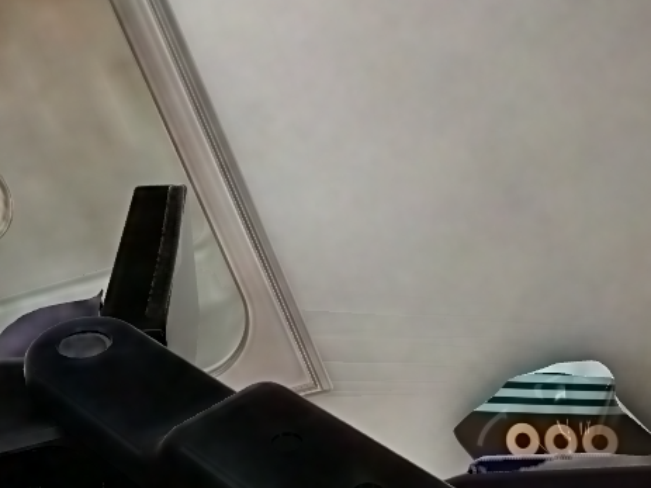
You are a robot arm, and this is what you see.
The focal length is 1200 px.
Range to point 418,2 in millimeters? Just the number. 621
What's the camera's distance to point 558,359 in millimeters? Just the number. 714
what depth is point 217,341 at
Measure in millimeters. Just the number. 777
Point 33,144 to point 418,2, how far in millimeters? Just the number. 314
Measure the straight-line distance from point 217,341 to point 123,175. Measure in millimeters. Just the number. 132
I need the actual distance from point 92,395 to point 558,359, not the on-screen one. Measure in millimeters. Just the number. 629
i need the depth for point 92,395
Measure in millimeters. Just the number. 108
